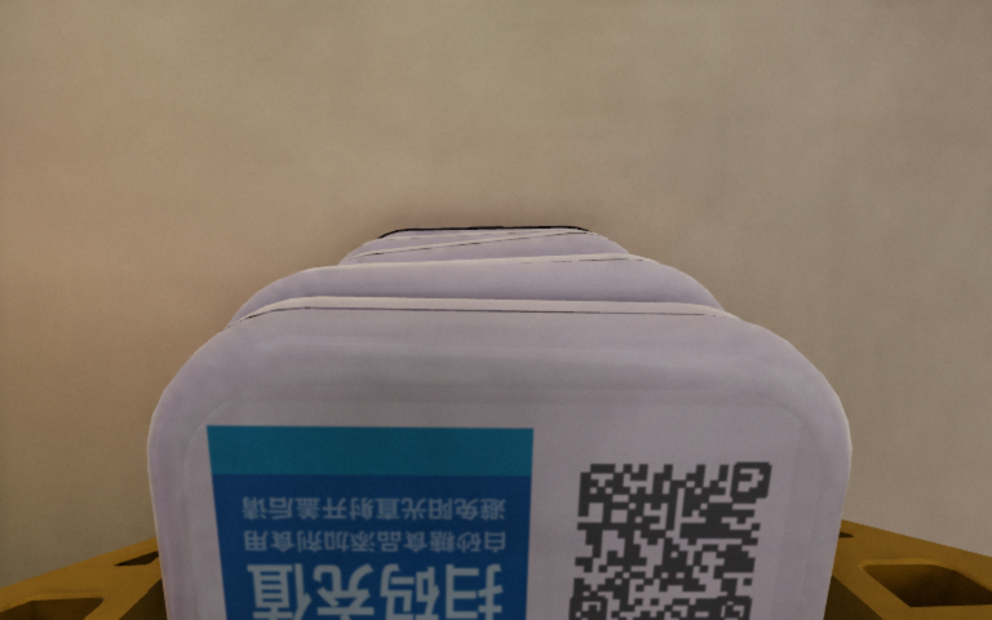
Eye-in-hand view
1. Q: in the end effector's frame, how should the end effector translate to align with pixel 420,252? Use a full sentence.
The in-plane displacement between the gripper axis and pixel 420,252 amounts to 11 millimeters left and 40 millimeters up.
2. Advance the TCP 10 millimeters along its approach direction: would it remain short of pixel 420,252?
Yes
